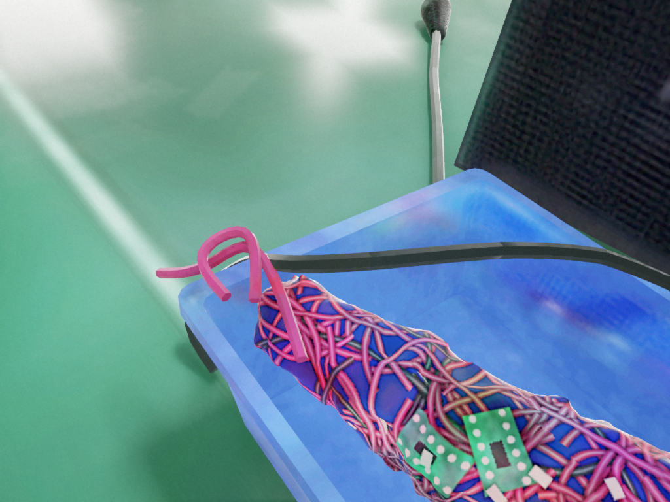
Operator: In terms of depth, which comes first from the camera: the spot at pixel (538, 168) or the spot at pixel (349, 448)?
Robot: The spot at pixel (349, 448).
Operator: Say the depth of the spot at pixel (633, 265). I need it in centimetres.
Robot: 19.0 cm.
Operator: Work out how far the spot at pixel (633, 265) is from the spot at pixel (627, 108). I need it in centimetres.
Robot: 8.3 cm.
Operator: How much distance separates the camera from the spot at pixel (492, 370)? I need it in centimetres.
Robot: 22.9 cm.
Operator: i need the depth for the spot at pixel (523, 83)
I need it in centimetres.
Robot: 27.0 cm.
